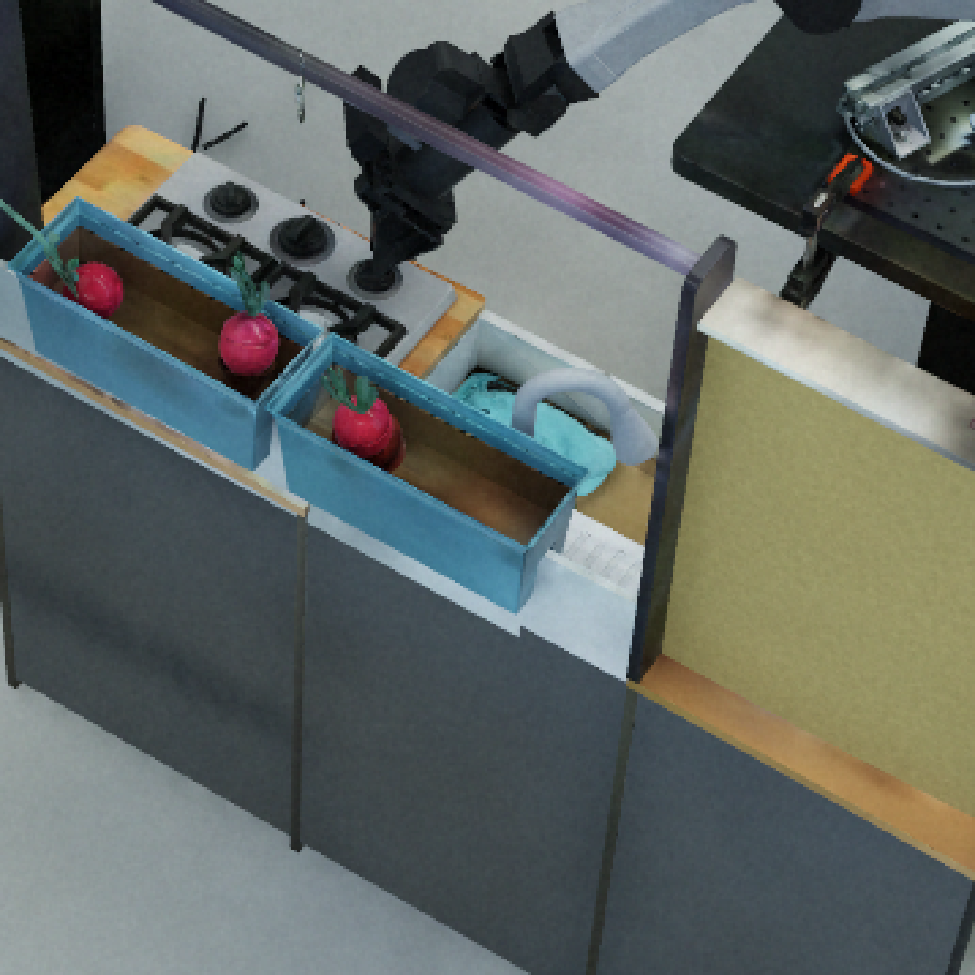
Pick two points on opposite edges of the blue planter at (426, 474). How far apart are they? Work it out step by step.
Actual size ~ 27.2 cm
Edges: (275, 394), (563, 547)
Size in pixels = sqrt((563 - 275)**2 + (547 - 394)**2) = 326 px
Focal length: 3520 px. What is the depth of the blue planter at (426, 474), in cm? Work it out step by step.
Depth = focal length * actual size / size in pixels = 3520 * 27.2 / 326 = 293.7 cm
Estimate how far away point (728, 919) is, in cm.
314.9
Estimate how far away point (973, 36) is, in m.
3.255
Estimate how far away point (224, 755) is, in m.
3.443
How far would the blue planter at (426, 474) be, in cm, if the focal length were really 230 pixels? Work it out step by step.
Depth = focal length * actual size / size in pixels = 230 * 27.2 / 326 = 19.2 cm
